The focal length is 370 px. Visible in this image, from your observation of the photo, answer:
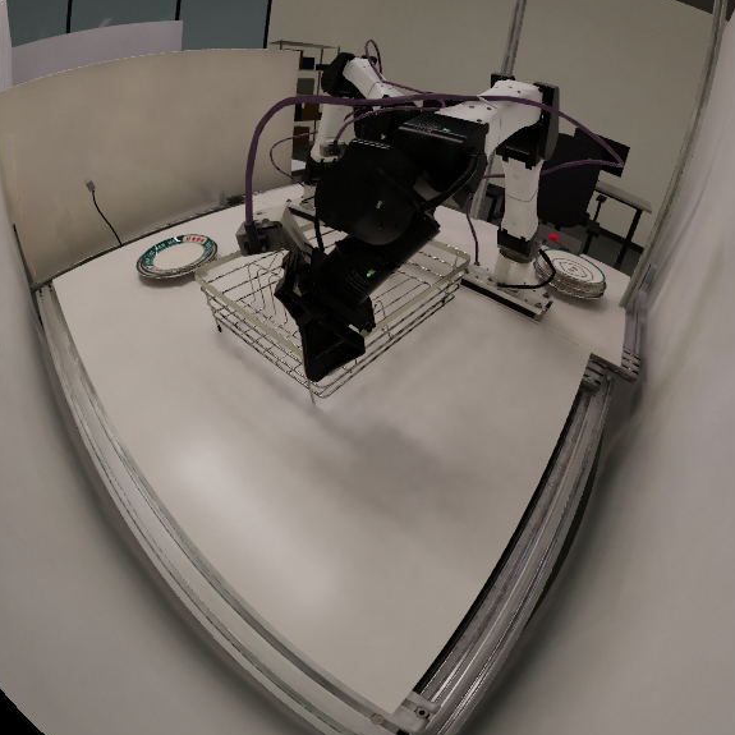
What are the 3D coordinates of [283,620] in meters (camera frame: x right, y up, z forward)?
(-0.088, -0.247, 0.295)

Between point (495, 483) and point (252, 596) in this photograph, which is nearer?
point (252, 596)

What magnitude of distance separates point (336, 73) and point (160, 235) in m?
0.640

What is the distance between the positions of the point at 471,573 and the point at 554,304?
25.43 inches

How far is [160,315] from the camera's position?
62.4 centimetres

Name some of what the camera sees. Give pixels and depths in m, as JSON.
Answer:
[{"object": "silver wire dish rack", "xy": [448, 248], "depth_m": 0.665}, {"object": "green rimmed plate", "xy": [166, 256], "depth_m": 0.764}]

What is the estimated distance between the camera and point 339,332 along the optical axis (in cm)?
33.9

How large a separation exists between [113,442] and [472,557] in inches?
19.60

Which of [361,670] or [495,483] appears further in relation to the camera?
[495,483]

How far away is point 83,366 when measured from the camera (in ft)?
1.721

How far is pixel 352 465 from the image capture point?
1.434 ft

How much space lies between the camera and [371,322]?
1.151ft

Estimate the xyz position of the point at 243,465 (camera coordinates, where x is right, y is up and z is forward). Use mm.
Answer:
(-153, -121, 422)

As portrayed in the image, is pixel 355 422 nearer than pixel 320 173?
Yes

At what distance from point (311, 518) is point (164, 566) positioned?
18.3 cm

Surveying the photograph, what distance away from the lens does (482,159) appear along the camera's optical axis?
0.878 feet

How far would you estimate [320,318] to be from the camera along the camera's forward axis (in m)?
0.327

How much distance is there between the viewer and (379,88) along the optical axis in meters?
0.597
